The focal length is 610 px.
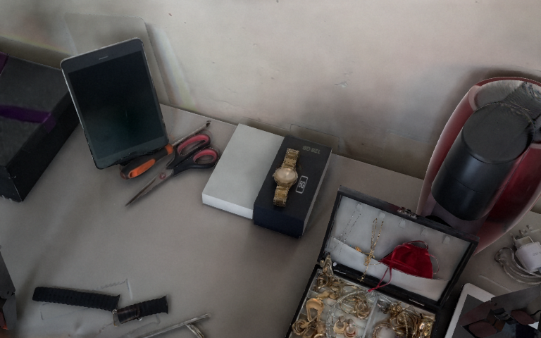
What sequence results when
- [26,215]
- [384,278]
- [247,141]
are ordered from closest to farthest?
[384,278]
[26,215]
[247,141]

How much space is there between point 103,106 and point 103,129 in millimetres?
41

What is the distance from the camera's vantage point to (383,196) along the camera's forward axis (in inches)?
43.01

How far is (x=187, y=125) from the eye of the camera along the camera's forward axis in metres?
1.168

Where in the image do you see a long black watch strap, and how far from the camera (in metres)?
(51, 292), 0.942 metres

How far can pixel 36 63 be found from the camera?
1.125 metres

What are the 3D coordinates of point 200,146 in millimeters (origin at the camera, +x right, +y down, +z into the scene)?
(-130, -41, 1126)

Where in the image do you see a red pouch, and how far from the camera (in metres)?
(398, 258), 0.907 metres

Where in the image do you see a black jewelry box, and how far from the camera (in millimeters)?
[448,240], 861 millimeters

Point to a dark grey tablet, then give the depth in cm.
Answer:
[124,85], 101.6 cm

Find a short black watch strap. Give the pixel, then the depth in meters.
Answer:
[134, 308], 0.933 meters

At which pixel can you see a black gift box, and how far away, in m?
(15, 186), 1.016 m

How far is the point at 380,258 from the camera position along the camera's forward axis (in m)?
0.930

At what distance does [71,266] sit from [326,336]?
16.57 inches

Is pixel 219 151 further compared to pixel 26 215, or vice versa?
pixel 219 151

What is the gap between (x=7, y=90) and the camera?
1078 mm

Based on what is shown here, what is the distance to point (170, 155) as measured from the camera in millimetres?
1122

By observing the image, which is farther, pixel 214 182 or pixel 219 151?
pixel 219 151

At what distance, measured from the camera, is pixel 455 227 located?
1022mm

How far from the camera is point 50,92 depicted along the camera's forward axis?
1081 mm

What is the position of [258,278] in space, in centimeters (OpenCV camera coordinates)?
(-1.9, 17.7, 98.1)

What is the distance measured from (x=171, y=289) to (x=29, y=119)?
384 mm

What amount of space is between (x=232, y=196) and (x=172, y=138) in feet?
0.629
